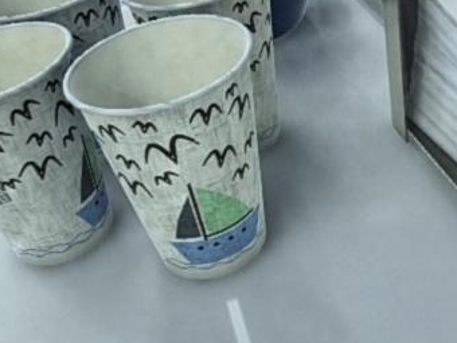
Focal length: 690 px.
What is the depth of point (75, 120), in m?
0.356
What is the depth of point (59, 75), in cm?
33.7
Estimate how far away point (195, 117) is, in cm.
29.1
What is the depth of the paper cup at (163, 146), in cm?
35.2
